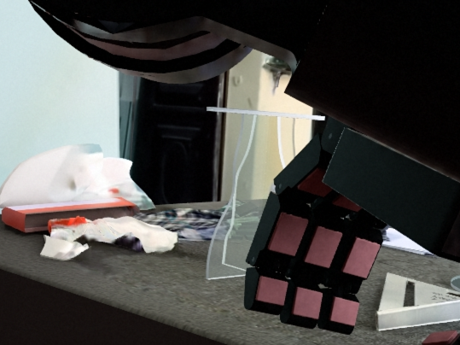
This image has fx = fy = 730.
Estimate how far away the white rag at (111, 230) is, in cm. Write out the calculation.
Actual size ~ 16.3 cm
Endpoints: (70, 224), (178, 241)
Size in the image = sqrt((178 - 70)**2 + (241 - 224)**2) = 109 px
Distance from the camera = focal length * actual size / size in the image = 730 * 16.3 / 109 = 109.2 cm
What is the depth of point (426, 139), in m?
0.208
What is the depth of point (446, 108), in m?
0.196
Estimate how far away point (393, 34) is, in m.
0.187
